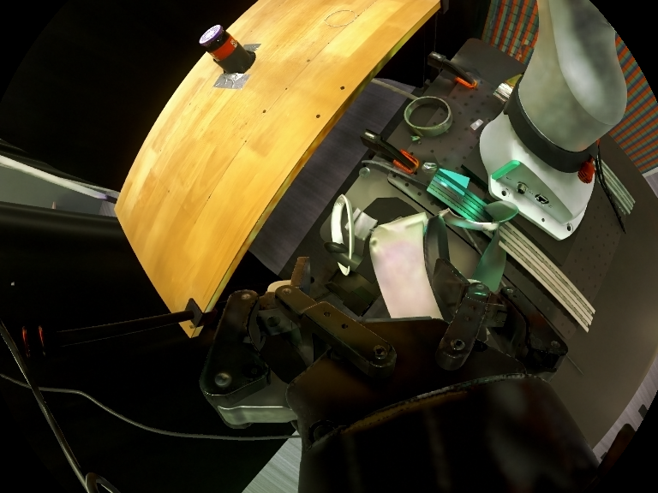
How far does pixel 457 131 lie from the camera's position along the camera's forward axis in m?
0.356

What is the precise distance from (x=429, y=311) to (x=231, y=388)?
0.186 m

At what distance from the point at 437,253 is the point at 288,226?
47.62 inches

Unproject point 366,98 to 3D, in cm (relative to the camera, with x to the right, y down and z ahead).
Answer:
(22.5, -89.7, 129.8)

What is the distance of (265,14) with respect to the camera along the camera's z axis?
1.686 ft

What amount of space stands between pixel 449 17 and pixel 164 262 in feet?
4.212

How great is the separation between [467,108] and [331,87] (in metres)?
0.267

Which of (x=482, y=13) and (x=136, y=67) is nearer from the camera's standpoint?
(x=482, y=13)

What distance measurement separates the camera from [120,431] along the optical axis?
0.210 metres

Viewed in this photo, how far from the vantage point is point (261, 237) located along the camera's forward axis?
1.429 meters

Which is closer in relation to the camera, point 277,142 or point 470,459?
point 470,459

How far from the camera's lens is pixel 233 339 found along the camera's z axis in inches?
3.15

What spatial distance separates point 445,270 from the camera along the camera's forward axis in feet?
0.467

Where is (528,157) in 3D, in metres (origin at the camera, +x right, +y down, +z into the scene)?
(0.238, -0.107, 0.214)

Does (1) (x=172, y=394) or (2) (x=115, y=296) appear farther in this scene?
(2) (x=115, y=296)

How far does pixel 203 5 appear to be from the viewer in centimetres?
56.2

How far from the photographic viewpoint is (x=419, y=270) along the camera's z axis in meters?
0.218

